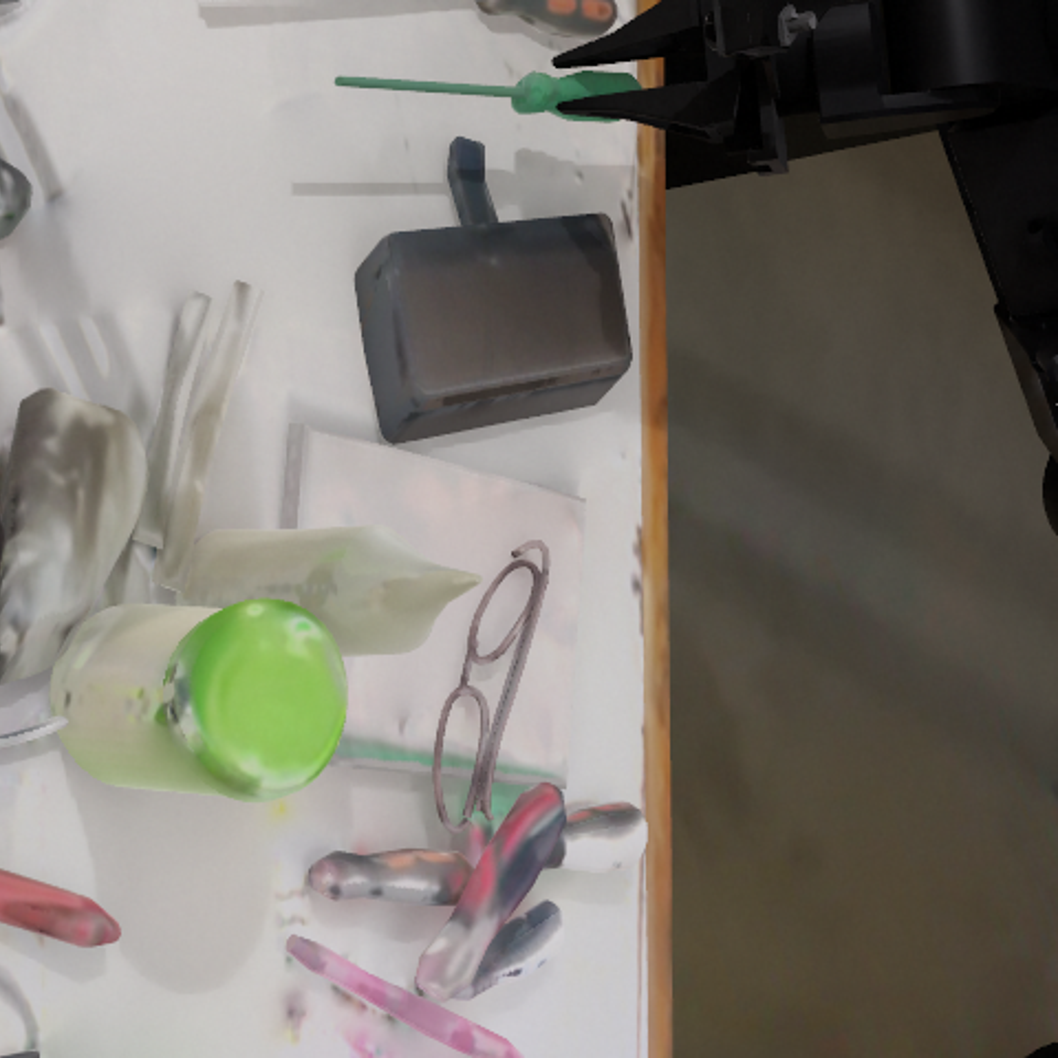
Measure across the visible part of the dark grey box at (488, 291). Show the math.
Physical size ≈ 13.8 cm
Edges: (458, 136), (514, 420)
Apparent size = √((514 - 458)² + (420 - 136)²) = 289 px
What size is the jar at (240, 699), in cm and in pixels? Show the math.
Physical size ≈ 12.1 cm
Edges: (51, 699), (347, 699)
Apparent size = 347 - 51 = 296 px
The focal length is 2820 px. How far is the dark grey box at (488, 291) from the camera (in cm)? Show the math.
Depth = focal length × physical size / apparent size = 2820 × 13.8 / 289 = 134.7 cm
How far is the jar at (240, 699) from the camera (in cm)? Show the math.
Depth = focal length × physical size / apparent size = 2820 × 12.1 / 296 = 115.3 cm
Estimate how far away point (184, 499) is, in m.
1.21
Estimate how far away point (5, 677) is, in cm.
112.3
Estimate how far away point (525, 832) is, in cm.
129.5
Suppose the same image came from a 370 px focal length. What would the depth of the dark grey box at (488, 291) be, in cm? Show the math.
Depth = focal length × physical size / apparent size = 370 × 13.8 / 289 = 17.7 cm
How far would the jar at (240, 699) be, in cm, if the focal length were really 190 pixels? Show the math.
Depth = focal length × physical size / apparent size = 190 × 12.1 / 296 = 7.8 cm
